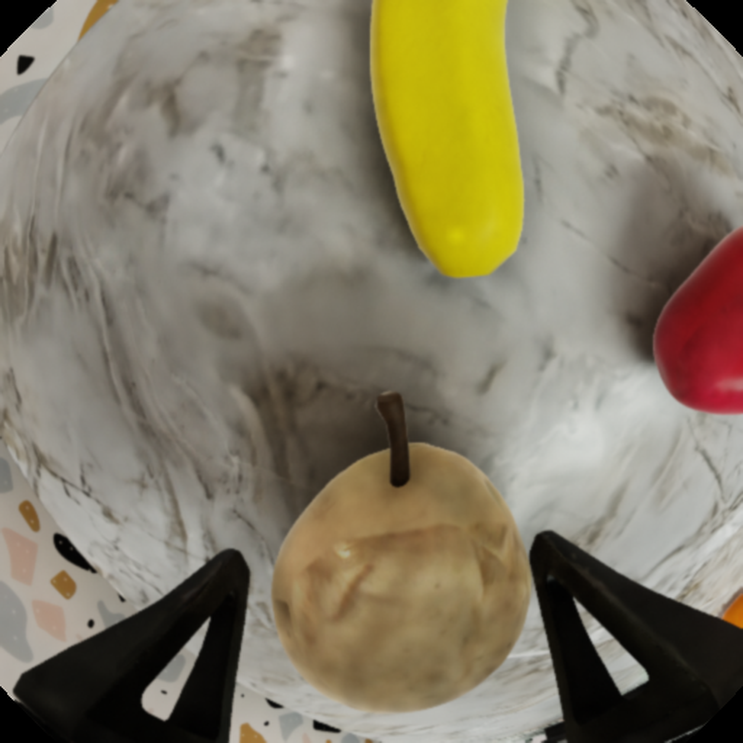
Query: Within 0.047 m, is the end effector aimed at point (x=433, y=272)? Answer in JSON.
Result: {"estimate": false}
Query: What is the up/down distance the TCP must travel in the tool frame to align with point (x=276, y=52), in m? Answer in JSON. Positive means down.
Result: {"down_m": -0.148}
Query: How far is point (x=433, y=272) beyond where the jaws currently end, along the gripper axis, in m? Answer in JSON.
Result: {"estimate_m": 0.023}
